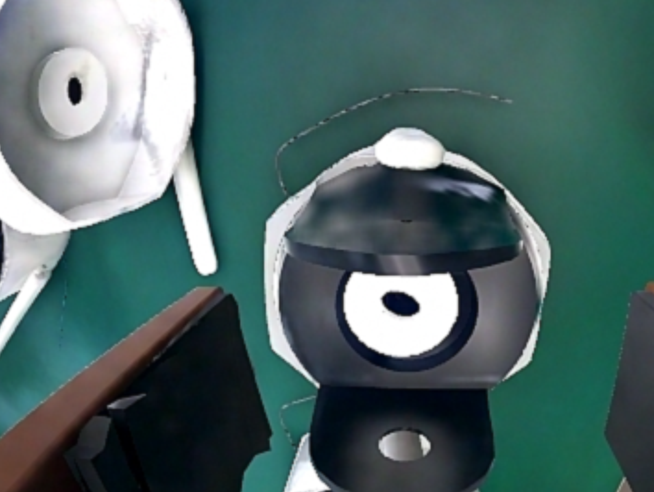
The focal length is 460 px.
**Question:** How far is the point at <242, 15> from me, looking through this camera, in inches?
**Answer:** approximately 8.8 in

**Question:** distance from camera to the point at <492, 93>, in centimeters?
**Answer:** approximately 20.9 cm

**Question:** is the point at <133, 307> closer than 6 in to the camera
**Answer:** no

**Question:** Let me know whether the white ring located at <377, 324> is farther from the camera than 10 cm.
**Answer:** yes

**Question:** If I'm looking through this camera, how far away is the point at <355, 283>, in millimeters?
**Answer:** approximately 168 mm

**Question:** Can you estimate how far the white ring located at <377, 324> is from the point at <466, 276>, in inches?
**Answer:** approximately 1.5 in

